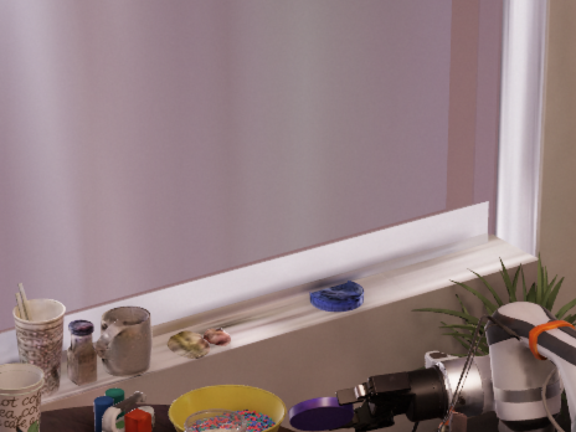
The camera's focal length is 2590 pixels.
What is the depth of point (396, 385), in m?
3.683
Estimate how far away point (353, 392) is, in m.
3.691
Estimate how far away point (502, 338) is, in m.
3.662
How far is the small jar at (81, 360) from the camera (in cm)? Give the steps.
Actual span ≈ 11.4 cm
Opposite edges: (79, 319), (83, 384)
Span in the image = √((83 - 79)² + (384 - 319)²) = 65 px
Depth = focal length × actual span / span in the image = 2590 × 11.4 / 65 = 454.2 cm
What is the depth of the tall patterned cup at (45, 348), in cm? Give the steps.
Actual span ≈ 7.5 cm
Opposite edges: (17, 348), (61, 348)
Span in the image = 61 - 17 = 44 px
Depth = focal length × actual span / span in the image = 2590 × 7.5 / 44 = 441.5 cm
